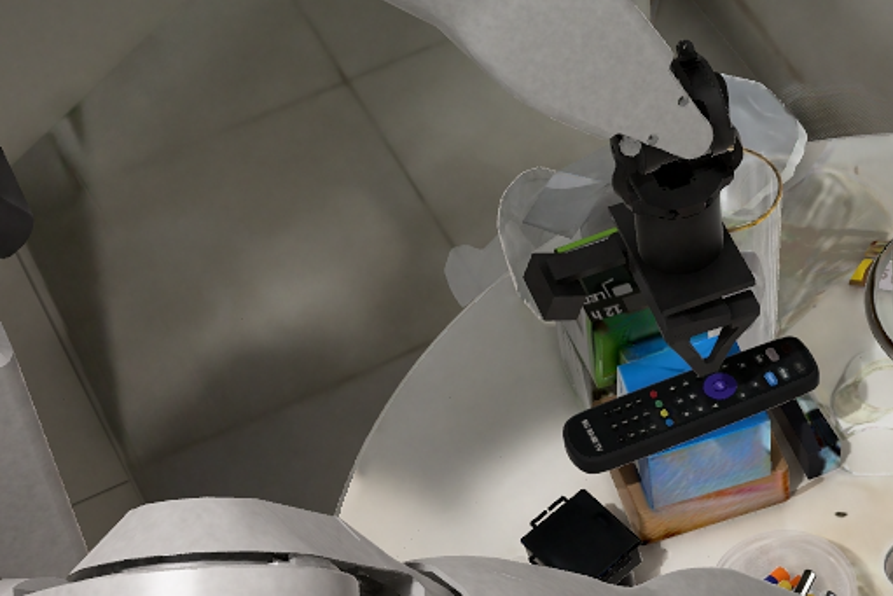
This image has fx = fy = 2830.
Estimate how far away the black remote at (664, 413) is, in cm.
201.8
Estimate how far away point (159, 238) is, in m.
3.326
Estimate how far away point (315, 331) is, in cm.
320.2
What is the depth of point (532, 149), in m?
3.364
